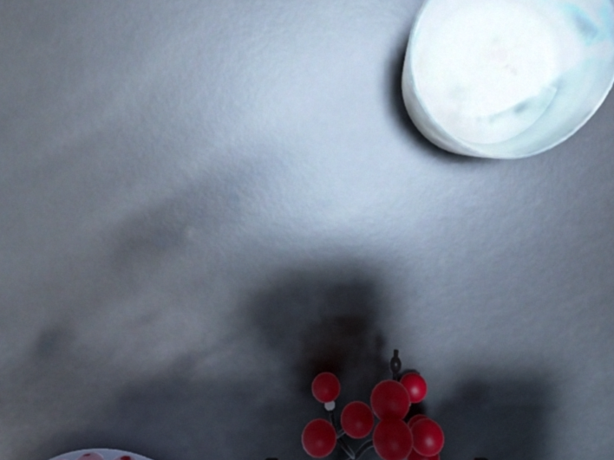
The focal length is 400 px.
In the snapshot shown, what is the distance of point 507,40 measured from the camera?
12.3cm

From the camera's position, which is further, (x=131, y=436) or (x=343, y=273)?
(x=131, y=436)

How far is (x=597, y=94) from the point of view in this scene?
0.110 metres

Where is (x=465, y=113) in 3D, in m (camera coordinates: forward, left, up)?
(0.129, -0.054, 0.040)

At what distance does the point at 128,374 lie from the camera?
17.9cm

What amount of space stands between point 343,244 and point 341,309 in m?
0.028

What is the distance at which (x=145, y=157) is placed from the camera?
15.9cm

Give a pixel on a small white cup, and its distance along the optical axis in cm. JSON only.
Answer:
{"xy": [536, 74], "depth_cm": 12.5}

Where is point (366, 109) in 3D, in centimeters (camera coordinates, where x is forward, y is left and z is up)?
(15.0, -2.3, 4.7)

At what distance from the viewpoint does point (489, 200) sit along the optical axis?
0.503 feet

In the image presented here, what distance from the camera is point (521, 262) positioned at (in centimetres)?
15.7

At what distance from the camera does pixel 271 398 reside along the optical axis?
17.7cm

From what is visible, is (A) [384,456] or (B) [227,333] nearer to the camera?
(A) [384,456]

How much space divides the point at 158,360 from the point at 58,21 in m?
0.137

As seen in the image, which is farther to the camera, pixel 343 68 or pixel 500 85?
pixel 343 68

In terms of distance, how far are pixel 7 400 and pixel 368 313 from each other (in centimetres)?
15.9

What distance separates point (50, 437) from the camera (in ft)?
0.613

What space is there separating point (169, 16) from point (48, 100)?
0.056 metres
